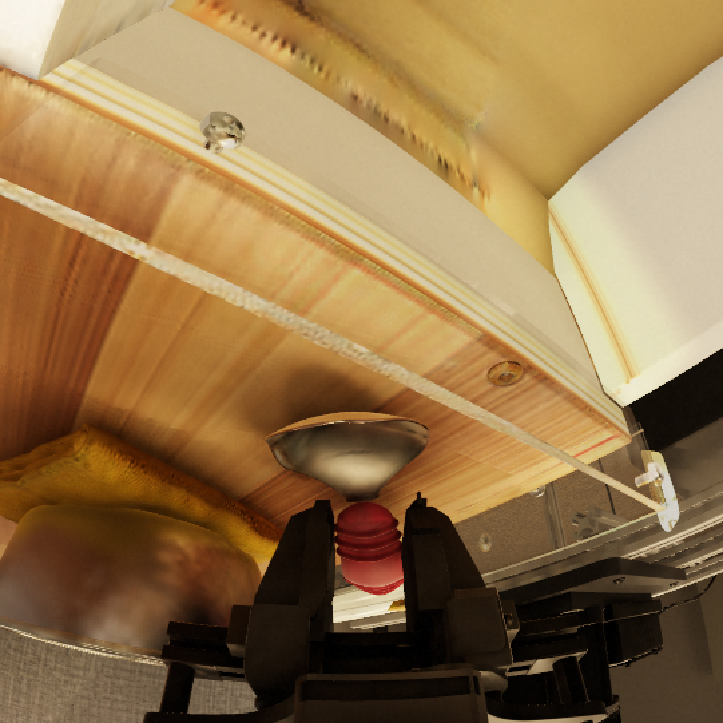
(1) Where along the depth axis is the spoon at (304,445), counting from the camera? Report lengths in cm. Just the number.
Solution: 9.9
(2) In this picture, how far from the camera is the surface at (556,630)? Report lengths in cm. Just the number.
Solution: 9.2
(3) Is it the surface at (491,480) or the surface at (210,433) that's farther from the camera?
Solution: surface at (491,480)
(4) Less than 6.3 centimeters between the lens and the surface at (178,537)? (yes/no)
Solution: No
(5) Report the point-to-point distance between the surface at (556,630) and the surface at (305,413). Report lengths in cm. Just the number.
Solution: 8.0
